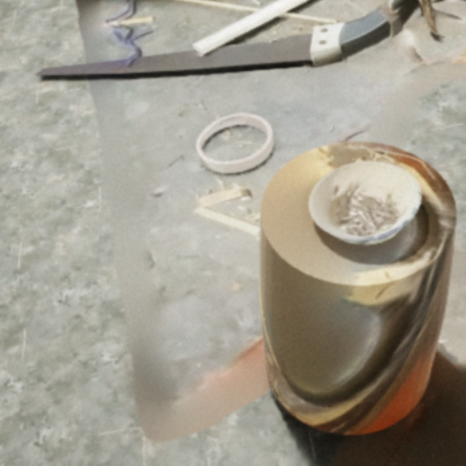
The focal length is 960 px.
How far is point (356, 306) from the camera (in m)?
0.691
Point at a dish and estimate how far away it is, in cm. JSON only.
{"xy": [360, 210], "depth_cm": 72.3}
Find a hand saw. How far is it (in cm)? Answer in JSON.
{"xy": [375, 26], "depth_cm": 121.5}
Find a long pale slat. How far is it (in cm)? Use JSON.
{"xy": [238, 30], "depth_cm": 127.5}
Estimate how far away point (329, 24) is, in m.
1.235
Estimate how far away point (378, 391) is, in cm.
77.1
